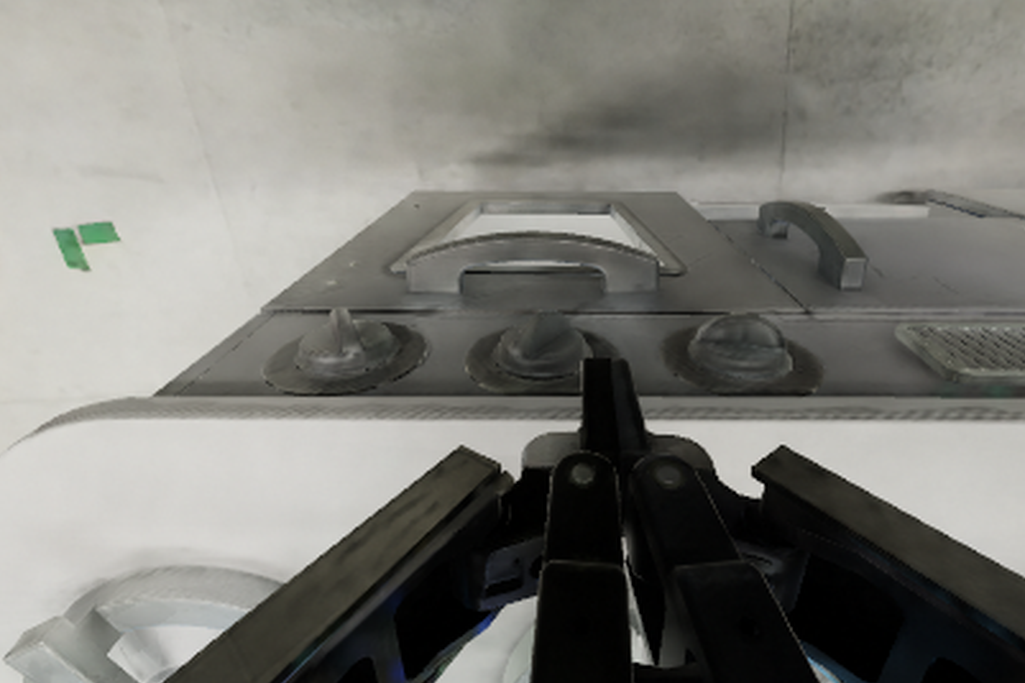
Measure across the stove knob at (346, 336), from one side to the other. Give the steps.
Real size ≈ 2.6 cm
Edges: (346, 307), (346, 375)
Size in pixels = 375 − 307 = 68 px
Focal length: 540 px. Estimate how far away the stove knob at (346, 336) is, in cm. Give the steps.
Distance = focal length × real size ÷ size in pixels = 540 × 2.6 ÷ 68 = 20.6 cm
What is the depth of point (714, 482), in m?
0.101
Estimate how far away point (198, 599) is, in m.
0.173
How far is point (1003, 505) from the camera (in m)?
0.172
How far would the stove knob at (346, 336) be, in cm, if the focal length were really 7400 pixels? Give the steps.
Distance = focal length × real size ÷ size in pixels = 7400 × 2.6 ÷ 68 = 282.9 cm
